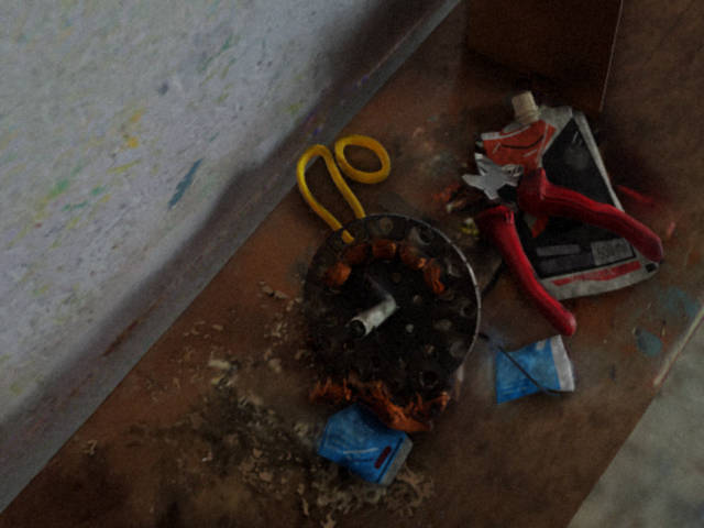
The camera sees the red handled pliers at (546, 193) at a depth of 69.4 centimeters.
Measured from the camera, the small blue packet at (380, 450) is 63.3 centimeters away.
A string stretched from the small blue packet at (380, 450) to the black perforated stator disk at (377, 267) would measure 14.0 centimeters.
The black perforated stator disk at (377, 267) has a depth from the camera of 63.2 centimeters.
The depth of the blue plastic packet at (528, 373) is 65.2 centimeters.
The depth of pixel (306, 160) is 73.1 centimeters.
